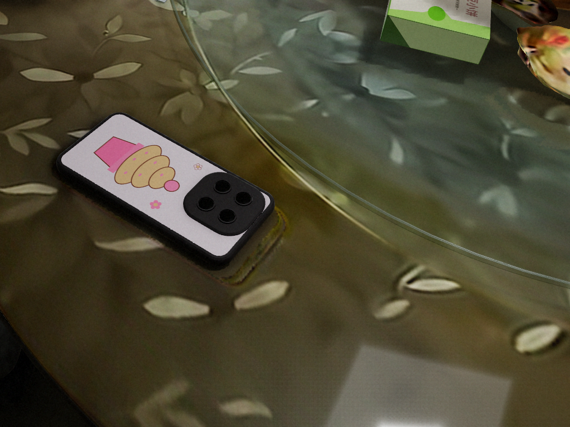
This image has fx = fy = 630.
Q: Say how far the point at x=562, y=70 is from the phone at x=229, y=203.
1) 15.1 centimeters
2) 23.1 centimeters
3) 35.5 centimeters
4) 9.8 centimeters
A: 3)
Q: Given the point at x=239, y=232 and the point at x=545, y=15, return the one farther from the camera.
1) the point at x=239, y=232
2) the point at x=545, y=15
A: 2)
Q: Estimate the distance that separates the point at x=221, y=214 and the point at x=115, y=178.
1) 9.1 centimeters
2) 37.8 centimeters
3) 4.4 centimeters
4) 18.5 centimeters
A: 1)
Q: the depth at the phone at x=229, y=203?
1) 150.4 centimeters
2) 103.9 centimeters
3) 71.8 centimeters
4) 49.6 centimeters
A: 4)
